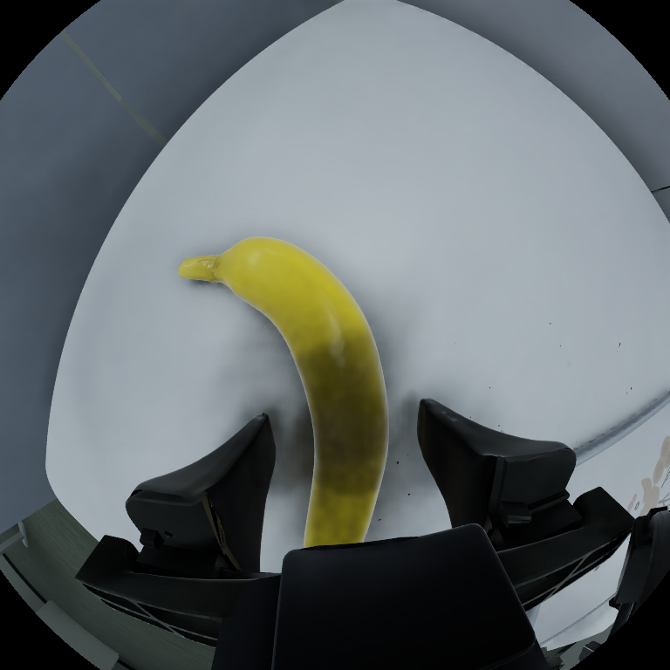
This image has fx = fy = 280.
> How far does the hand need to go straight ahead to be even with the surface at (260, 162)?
48 mm along the approach axis.
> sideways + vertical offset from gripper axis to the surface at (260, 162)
Shift 45 mm left and 128 mm up.
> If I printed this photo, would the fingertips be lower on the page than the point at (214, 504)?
No.
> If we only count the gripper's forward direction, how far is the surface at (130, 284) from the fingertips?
I'd say 36 mm.
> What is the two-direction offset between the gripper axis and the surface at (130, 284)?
The gripper should go 126 mm left and 63 mm up.
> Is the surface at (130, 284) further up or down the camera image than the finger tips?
In the camera image, the surface at (130, 284) appears further up.
